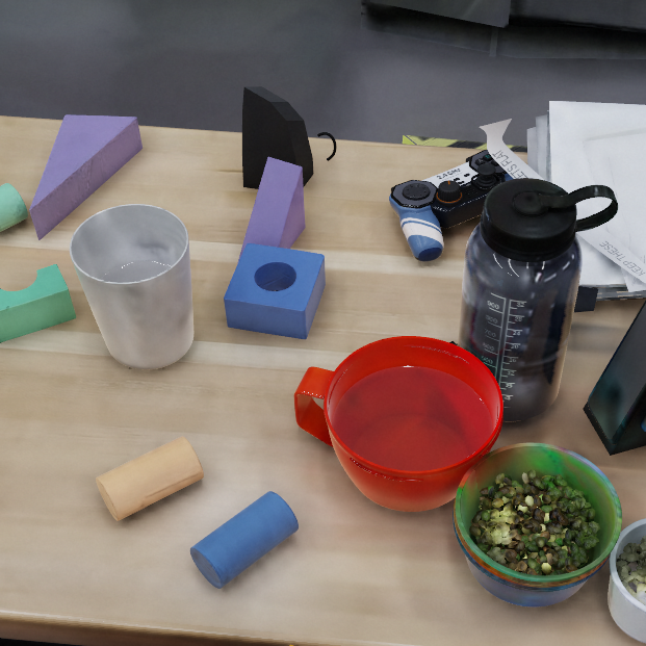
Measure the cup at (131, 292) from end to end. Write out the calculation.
Real size ≈ 14.1 cm
Edge pixels: (126, 205), (137, 369)
Apparent size = √((137 − 126)² + (369 − 205)²) = 164 px
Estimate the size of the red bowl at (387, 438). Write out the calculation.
Real size ≈ 14.1 cm
Edge pixels: (344, 468), (467, 351)
Apparent size = √((467 − 344)² + (468 − 351)²) = 170 px
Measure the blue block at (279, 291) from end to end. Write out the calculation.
Real size ≈ 8.7 cm
Edge pixels: (229, 283), (321, 298)
Apparent size = √((321 − 229)² + (298 − 283)²) = 93 px
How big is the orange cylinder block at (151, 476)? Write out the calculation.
Real size ≈ 7.9 cm
Edge pixels: (104, 500), (196, 454)
Apparent size = √((196 − 104)² + (500 − 454)²) = 103 px
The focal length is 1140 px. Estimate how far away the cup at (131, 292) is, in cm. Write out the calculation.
Depth = focal length × real size / apparent size = 1140 × 14.1 / 164 = 98.0 cm
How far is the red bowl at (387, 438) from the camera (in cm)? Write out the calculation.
Depth = focal length × real size / apparent size = 1140 × 14.1 / 170 = 94.6 cm
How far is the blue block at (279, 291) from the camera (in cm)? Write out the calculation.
Depth = focal length × real size / apparent size = 1140 × 8.7 / 93 = 106.6 cm
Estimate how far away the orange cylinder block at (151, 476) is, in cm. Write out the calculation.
Depth = focal length × real size / apparent size = 1140 × 7.9 / 103 = 87.4 cm
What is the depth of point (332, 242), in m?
1.117
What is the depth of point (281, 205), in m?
1.080
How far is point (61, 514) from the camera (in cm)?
90.6
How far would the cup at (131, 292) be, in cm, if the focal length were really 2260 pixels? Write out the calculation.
Depth = focal length × real size / apparent size = 2260 × 14.1 / 164 = 194.3 cm
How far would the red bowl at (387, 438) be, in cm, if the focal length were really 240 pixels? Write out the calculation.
Depth = focal length × real size / apparent size = 240 × 14.1 / 170 = 19.9 cm
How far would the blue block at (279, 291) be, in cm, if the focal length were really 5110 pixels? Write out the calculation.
Depth = focal length × real size / apparent size = 5110 × 8.7 / 93 = 478.0 cm
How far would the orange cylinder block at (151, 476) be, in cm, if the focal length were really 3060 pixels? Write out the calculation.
Depth = focal length × real size / apparent size = 3060 × 7.9 / 103 = 234.7 cm
